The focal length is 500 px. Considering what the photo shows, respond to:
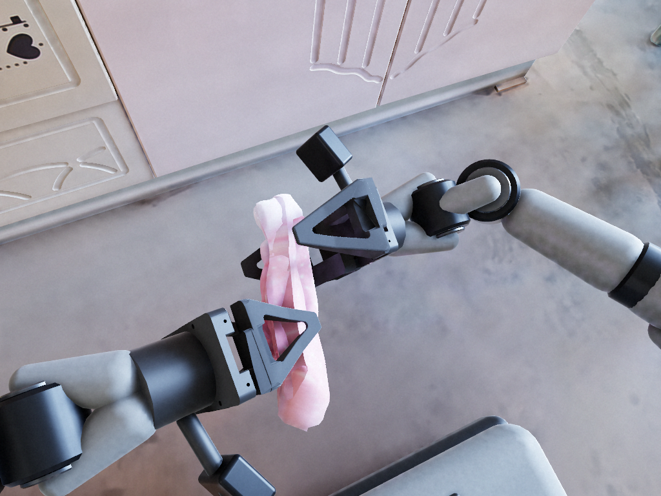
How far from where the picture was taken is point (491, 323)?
2.922 feet

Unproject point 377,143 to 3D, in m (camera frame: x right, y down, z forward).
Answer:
(0.093, -0.208, 1.003)

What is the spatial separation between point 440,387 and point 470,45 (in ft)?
1.888

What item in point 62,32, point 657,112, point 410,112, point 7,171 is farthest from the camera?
point 657,112

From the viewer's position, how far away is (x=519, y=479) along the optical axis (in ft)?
2.008

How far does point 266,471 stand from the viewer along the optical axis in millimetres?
765

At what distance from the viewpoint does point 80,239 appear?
86.5 centimetres

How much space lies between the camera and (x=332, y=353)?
841 millimetres

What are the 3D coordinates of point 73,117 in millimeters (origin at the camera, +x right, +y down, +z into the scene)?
(-317, -161, 620)

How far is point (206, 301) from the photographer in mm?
850

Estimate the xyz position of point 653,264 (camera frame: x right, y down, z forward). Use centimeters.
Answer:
(29.3, 1.5, 45.6)

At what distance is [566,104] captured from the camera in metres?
1.092

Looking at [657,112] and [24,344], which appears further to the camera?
[657,112]

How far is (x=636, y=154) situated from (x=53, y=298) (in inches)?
45.72

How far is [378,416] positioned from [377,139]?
0.526 m

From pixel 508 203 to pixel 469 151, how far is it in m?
0.550

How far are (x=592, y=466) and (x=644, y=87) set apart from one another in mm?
834

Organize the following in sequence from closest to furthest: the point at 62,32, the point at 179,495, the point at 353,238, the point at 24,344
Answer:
the point at 353,238 < the point at 62,32 < the point at 179,495 < the point at 24,344

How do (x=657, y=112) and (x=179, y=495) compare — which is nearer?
(x=179, y=495)

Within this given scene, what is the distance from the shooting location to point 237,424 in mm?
784

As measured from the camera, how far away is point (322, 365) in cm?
40.9

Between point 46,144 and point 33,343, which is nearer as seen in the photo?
point 46,144

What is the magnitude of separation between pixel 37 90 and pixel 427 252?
462 millimetres
